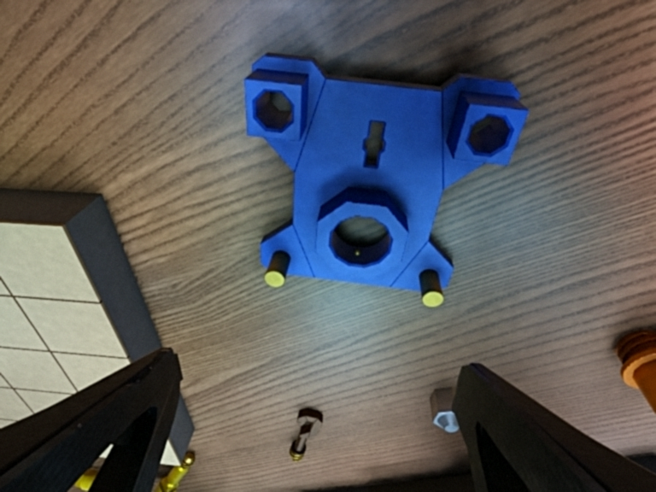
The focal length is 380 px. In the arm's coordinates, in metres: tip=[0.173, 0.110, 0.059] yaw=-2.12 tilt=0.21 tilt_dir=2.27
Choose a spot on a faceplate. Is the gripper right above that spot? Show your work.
Faceplate: at (429, 161)
Where the gripper would land: (344, 188)
Error right in the picture ≈ 0.038 m
Error up in the picture ≈ 0.017 m
Picture right, in the arm's axes = (cos(yaw), sin(yaw)) = (cos(-2.12), sin(-2.12)) = (-0.522, -0.853)
Picture up, in the arm's axes = (-sin(yaw), cos(yaw)) = (0.853, -0.522)
Move = error right × picture right + error up × picture up = 0.038 × (-0.522, -0.853) + 0.017 × (0.853, -0.522) = (-0.005, -0.041) m
New position = tip + move = (0.173, 0.110) + (-0.005, -0.041) = (0.168, 0.069) m
Length of the move = √((-0.005)² + (-0.041)²) = 0.041 m
Lined up (within 0.02 m)? 0.041 ≥ 0.02, so no
